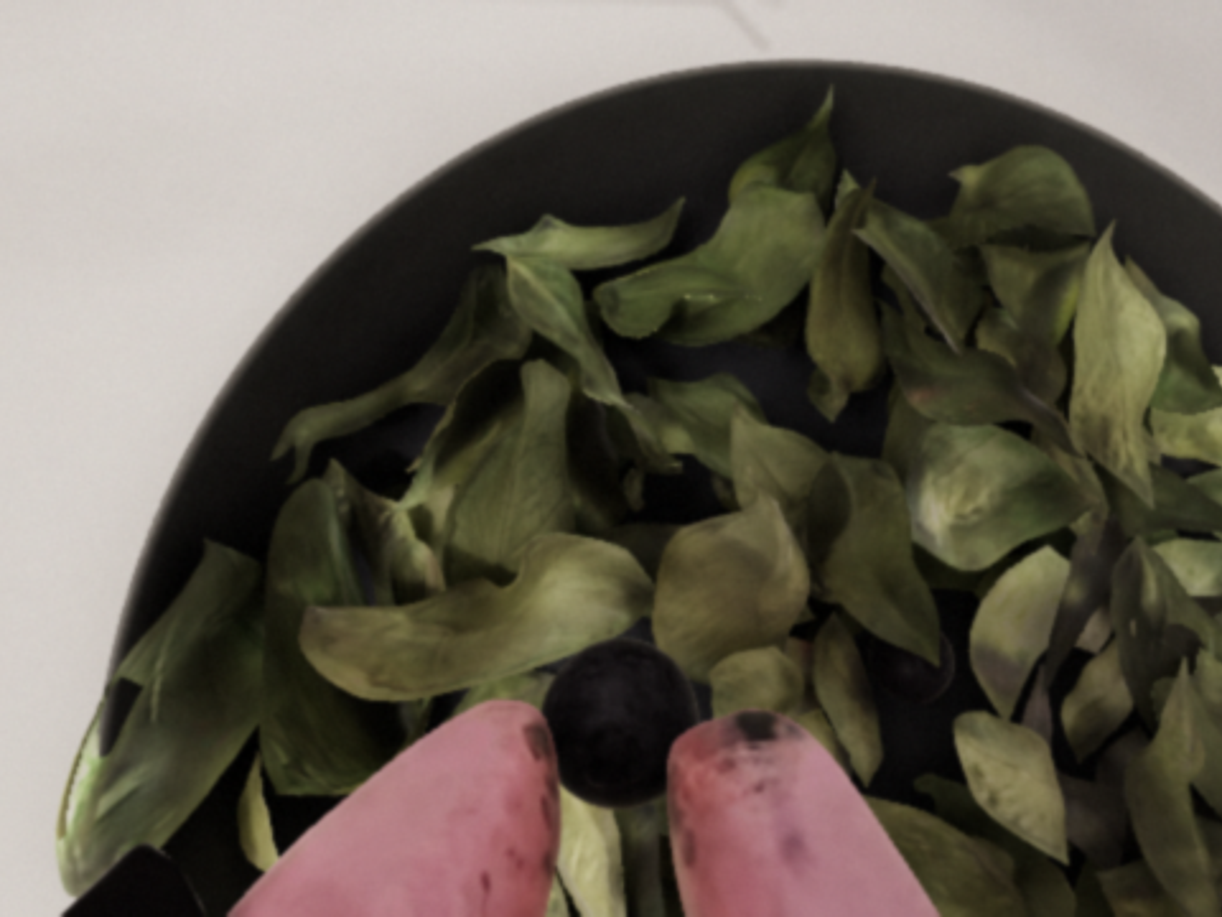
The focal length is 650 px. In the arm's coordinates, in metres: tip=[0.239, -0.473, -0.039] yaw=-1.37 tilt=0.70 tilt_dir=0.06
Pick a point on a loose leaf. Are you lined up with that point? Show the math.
Loose leaf: at (721, 561)
Where the gripper would land if lowered straight down: (556, 630)
Error right in the picture ≈ 0.027 m
Error up in the picture ≈ 0.015 m
Picture right, in the arm's axes = (cos(yaw), sin(yaw)) = (cos(-1.37), sin(-1.37)) = (0.199, -0.980)
Picture up, in the arm's axes = (-sin(yaw), cos(yaw)) = (0.980, 0.199)
Move = error right × picture right + error up × picture up = 0.027 × (0.199, -0.980) + 0.015 × (0.980, 0.199) = (0.020, -0.023) m
Target = tip + move = (0.239, -0.473) + (0.020, -0.023) = (0.259, -0.496) m
Distance to move = √(0.020² + (-0.023)²) = 0.030 m
Lined up (within 0.02 m)? 0.030 ≥ 0.02, so no
